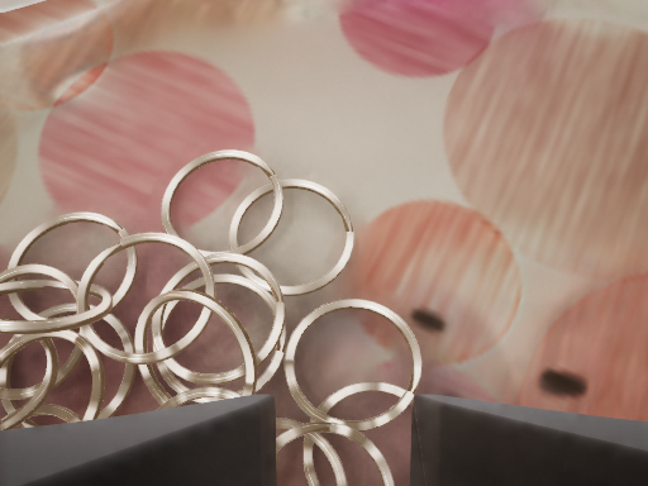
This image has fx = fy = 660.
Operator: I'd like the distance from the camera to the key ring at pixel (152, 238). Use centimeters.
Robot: 12.2 centimeters
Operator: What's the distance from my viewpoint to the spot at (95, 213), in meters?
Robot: 0.132 meters
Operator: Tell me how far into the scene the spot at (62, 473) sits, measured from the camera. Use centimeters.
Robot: 1.9 centimeters
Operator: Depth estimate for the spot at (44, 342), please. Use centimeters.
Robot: 11.7 centimeters
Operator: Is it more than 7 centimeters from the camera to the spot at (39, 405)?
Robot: Yes
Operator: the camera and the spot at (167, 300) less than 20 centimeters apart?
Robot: Yes
